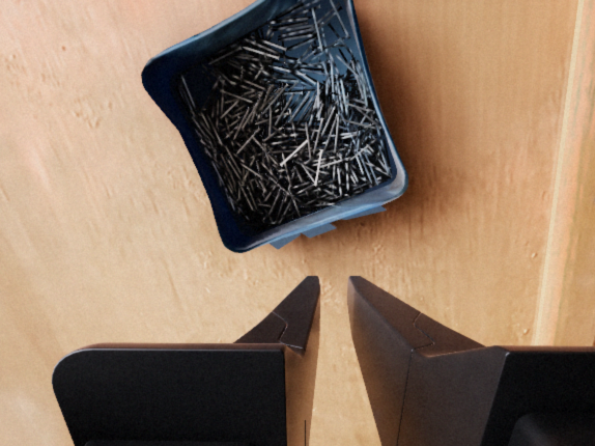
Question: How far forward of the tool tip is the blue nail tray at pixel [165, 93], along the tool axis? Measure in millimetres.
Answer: 89 millimetres along the approach axis.

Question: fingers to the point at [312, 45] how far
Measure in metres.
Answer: Roughly 0.129 metres.

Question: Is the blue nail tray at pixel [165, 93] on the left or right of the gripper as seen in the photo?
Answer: The blue nail tray at pixel [165, 93]? left.

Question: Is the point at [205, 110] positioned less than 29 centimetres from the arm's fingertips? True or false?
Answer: True.

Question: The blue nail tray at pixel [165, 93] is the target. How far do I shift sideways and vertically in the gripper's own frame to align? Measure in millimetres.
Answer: Move the gripper 86 millimetres left and 70 millimetres up.

